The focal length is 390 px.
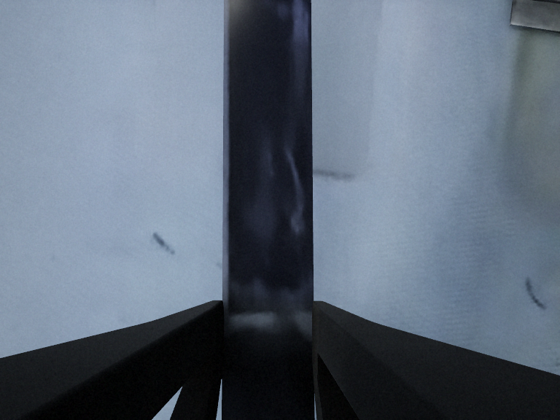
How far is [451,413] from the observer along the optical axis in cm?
2.8

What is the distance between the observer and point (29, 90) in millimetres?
161

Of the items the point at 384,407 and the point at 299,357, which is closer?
the point at 384,407

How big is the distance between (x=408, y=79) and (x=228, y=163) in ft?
0.318

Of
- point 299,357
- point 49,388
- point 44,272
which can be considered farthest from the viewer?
point 44,272

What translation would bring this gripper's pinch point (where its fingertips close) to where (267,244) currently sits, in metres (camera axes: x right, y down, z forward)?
(0.000, -0.020, 0.000)

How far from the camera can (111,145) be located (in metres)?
0.159

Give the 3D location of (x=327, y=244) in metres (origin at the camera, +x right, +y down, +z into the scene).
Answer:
(0.019, 0.014, 0.155)

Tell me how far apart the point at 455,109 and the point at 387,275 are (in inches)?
2.87

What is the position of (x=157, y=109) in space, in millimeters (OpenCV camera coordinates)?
(-50, -41, 160)

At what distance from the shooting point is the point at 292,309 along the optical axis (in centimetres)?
10.0

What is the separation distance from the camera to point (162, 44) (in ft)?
0.532

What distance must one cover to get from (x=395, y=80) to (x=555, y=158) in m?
0.071

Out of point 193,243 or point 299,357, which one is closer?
point 299,357

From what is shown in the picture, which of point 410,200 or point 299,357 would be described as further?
point 410,200

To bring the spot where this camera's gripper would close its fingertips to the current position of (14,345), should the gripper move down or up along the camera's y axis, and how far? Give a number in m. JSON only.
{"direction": "down", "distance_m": 0.023}

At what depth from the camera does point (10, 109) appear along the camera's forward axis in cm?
16.0

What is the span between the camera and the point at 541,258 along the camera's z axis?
15.4 centimetres

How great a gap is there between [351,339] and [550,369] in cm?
14.2

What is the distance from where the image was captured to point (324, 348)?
0.246 ft

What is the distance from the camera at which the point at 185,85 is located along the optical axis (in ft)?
0.527

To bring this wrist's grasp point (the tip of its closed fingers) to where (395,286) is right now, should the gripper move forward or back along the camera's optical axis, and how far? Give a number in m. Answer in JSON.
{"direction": "forward", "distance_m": 0.053}

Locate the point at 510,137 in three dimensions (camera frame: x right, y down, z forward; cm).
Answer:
(9.3, -2.9, 15.8)

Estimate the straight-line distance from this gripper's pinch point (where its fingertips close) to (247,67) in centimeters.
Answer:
6.7

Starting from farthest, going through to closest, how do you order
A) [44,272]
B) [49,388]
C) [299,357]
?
[44,272] > [299,357] > [49,388]

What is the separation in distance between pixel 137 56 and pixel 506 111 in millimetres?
152

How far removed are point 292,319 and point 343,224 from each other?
6.4cm
